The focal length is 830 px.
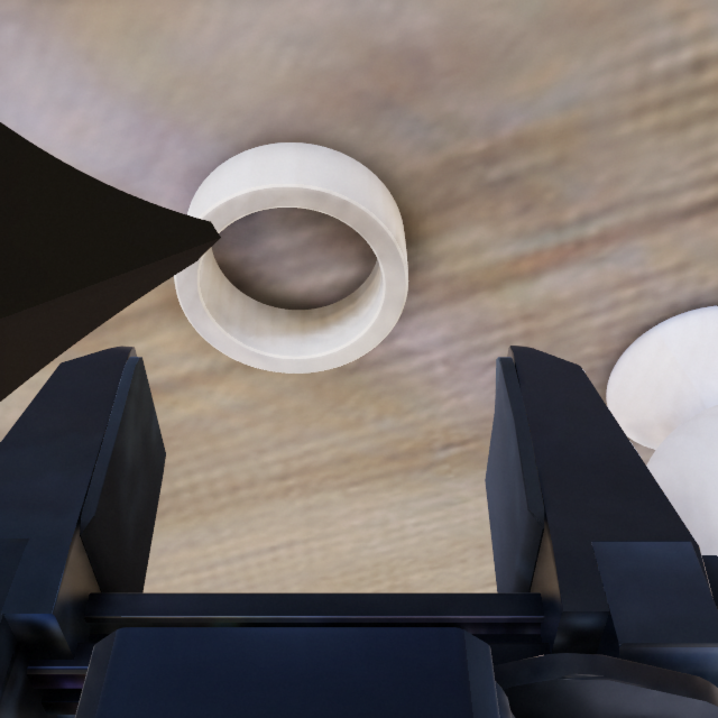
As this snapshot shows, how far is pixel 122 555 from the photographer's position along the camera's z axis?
10.5 centimetres

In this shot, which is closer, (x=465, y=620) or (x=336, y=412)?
(x=465, y=620)

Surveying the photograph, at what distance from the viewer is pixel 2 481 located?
0.322ft

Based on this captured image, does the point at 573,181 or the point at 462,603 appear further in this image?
the point at 573,181

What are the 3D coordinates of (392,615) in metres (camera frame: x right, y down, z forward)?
(0.004, 0.029, 0.094)

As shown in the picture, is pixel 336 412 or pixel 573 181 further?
pixel 336 412

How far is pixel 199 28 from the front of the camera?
0.135 m

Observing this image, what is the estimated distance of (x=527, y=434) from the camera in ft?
0.346

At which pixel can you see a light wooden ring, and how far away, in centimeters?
[321,337], 16.4 centimeters

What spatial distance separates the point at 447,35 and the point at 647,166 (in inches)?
1.78

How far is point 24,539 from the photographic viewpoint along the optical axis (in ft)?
0.299

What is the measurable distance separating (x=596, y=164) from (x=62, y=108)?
9.5cm

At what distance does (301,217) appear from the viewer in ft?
0.518

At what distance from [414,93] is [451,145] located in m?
0.012

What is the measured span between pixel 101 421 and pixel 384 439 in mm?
100

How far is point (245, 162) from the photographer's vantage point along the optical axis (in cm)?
14.4

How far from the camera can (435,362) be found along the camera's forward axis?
0.599 ft

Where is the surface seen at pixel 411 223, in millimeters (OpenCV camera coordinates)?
(10, -26, 159)
